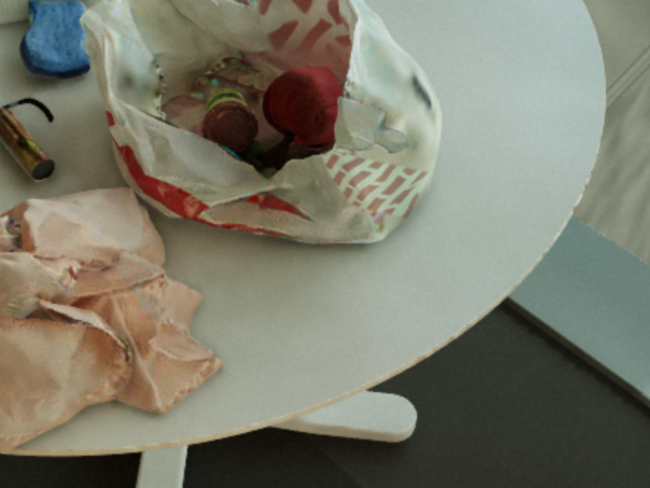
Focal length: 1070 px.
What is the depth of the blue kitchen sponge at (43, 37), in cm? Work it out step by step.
True span ≈ 6.2 cm
Edges: (22, 36), (82, 40)
Apparent span = sqrt((82 - 22)^2 + (40 - 36)^2) = 60 px
Distance from the camera = focal length * true span / apparent span = 1070 * 6.2 / 60 = 110.6 cm
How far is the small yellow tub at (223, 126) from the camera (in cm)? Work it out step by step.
True span ≈ 5.6 cm
Edges: (206, 106), (257, 132)
Apparent span = sqrt((257 - 206)^2 + (132 - 106)^2) = 57 px
Distance from the camera = focal length * true span / apparent span = 1070 * 5.6 / 57 = 105.1 cm
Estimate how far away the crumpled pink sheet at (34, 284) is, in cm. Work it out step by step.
True span ≈ 17.6 cm
Edges: (11, 207), (74, 415)
Apparent span = sqrt((74 - 11)^2 + (415 - 207)^2) = 217 px
Distance from the camera = focal length * true span / apparent span = 1070 * 17.6 / 217 = 86.8 cm
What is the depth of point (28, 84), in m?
1.097
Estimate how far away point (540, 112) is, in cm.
104.7
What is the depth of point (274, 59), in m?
1.073
